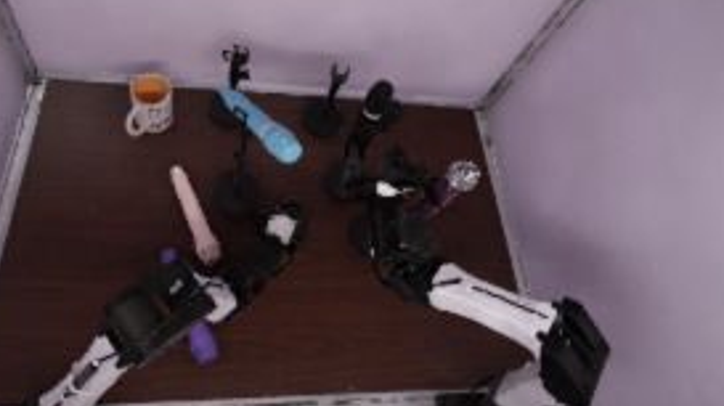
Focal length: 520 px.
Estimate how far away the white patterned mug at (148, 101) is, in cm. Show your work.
Physical size ~ 13.2 cm
Opposite edges: (148, 74), (148, 132)
Size in pixels = 132 - 74 = 58 px
Depth = focal length * physical size / size in pixels = 520 * 13.2 / 58 = 118.3 cm
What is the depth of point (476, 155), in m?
1.38
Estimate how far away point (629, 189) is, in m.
0.98
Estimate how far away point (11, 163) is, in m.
1.17
